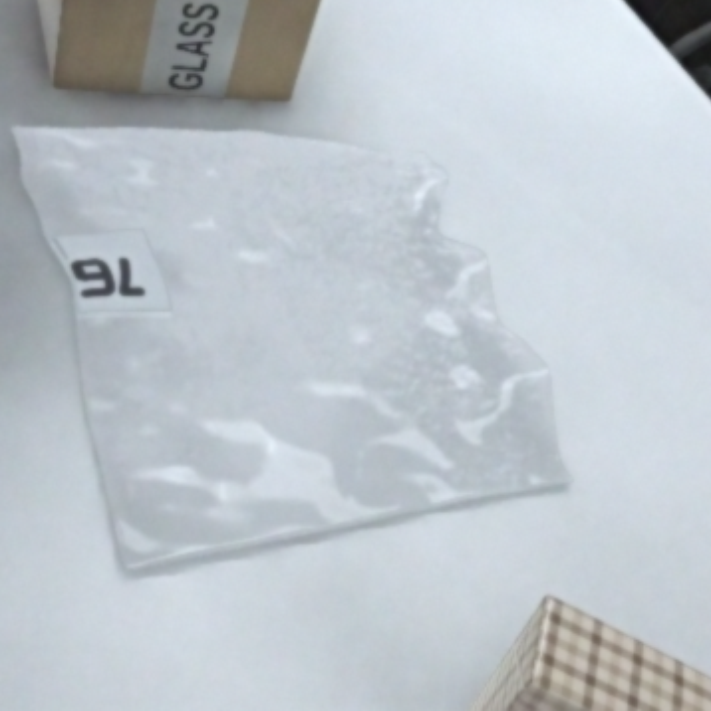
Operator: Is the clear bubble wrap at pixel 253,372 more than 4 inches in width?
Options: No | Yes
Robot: Yes
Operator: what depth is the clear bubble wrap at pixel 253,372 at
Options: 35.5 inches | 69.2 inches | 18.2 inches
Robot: 18.2 inches
